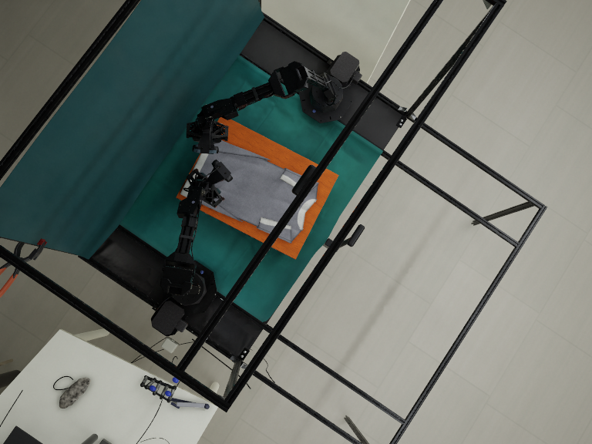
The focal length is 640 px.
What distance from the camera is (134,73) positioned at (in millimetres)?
1800

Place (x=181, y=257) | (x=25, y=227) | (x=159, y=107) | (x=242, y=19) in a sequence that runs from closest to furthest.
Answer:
1. (x=25, y=227)
2. (x=181, y=257)
3. (x=159, y=107)
4. (x=242, y=19)

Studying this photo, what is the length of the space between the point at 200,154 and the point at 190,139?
0.426ft

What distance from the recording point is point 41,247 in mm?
1926

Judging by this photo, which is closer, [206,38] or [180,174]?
[206,38]

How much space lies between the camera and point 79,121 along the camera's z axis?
5.463ft

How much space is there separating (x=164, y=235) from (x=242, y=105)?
0.637 m

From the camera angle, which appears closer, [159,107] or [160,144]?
[159,107]

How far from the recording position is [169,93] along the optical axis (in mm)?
2202

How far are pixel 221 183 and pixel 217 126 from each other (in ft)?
0.785

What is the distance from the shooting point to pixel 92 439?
2.337 metres

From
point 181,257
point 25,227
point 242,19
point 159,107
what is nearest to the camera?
point 25,227

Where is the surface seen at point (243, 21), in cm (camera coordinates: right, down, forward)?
(-20.4, -77.3, 246.8)

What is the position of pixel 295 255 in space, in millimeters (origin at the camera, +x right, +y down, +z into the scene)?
(-1, 128, 2431)

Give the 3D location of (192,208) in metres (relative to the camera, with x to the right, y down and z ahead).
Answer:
(-0.345, -0.045, 2.126)

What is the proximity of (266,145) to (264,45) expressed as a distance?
0.446m

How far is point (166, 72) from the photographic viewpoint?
6.715 feet

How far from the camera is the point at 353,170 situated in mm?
2574

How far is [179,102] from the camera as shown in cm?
235.8

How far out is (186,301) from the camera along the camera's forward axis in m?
2.371

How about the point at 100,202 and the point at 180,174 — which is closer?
the point at 100,202

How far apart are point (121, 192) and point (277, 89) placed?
0.706 meters

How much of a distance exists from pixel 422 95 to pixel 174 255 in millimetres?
1064
